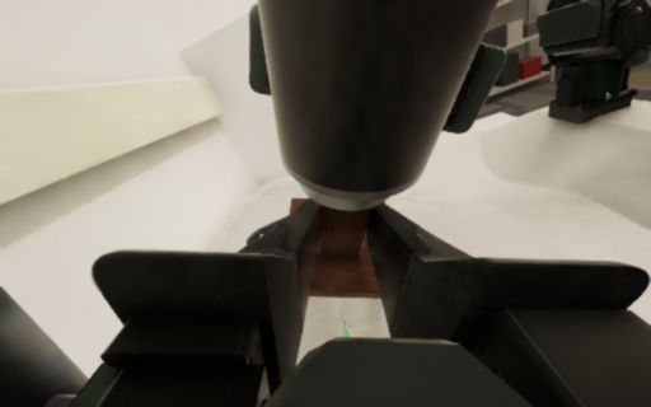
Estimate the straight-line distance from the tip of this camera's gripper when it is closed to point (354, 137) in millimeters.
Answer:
63

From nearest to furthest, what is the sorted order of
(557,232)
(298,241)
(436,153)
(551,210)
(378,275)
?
(298,241) < (378,275) < (557,232) < (551,210) < (436,153)

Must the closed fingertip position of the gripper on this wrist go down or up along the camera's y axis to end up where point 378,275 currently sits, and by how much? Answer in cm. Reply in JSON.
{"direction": "down", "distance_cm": 2.6}

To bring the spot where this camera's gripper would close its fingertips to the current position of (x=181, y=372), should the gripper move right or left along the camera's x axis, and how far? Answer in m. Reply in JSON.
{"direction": "left", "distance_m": 0.033}

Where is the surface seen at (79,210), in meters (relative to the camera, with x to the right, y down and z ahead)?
(-0.404, 0.011, 0.380)

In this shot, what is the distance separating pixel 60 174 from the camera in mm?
337

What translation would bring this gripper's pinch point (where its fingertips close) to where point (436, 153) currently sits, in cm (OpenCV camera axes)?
(28.8, -13.6, 50.4)

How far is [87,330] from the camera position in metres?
0.346

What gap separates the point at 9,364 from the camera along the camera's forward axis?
0.034 m

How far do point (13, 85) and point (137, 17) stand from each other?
425 millimetres

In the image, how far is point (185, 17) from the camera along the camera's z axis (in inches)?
32.76

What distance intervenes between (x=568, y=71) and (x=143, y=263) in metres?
0.522

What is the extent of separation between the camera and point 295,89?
0.164ft

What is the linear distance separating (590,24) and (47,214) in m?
0.765

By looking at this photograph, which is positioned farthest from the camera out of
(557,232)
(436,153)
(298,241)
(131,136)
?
(436,153)

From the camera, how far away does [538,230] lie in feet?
1.043

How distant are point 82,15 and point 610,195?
977mm

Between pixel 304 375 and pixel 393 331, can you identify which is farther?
pixel 393 331

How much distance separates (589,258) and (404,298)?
1.131ft

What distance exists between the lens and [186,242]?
1.825ft

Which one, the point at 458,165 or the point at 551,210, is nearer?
the point at 551,210

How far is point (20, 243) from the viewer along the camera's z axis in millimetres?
310

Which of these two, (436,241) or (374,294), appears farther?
(374,294)

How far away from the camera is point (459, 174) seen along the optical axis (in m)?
0.496

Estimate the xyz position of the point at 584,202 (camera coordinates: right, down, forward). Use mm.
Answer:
(366, -1, 327)

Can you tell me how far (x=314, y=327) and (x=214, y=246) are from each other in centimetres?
42.7

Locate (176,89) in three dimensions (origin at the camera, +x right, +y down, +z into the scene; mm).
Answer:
(-400, -304, 618)
